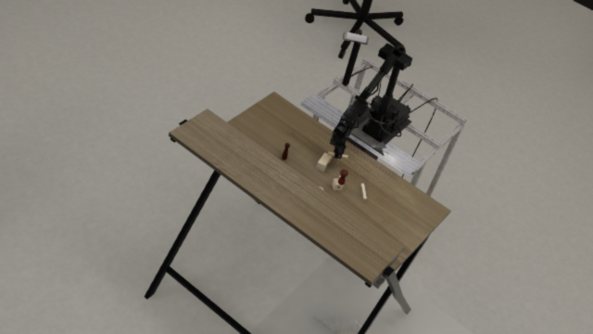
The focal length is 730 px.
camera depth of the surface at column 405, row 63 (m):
2.4
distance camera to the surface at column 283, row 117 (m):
2.7
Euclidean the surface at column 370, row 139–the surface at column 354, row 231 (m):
0.6
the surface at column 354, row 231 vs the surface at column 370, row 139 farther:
surface at column 370, row 139
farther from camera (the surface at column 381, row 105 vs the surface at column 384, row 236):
surface at column 381, row 105
